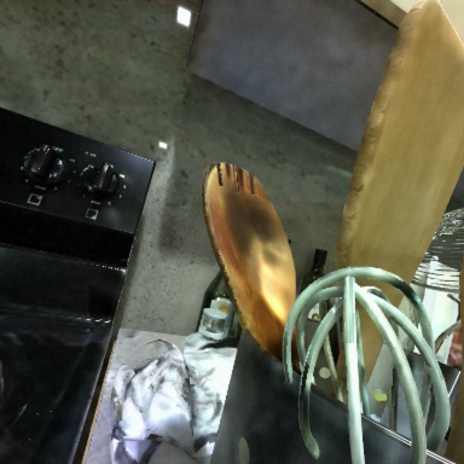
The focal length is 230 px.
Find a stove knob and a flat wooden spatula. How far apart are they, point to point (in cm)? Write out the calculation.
Stove knob: pixel (51, 168), depth ~ 33.4 cm
Flat wooden spatula: pixel (413, 193), depth ~ 7.9 cm
Difference across the image ~ 31.5 cm
Depth difference = 33.4 - 7.9 = 25.5 cm
Total distance = sqrt(difference across the image**2 + depth difference**2) = sqrt(31.5**2 + 25.5**2) = 40.5 cm
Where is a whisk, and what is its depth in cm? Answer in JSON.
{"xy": [340, 286], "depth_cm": 6.1}
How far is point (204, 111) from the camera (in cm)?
54.2
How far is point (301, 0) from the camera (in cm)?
33.7
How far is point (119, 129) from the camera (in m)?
0.487
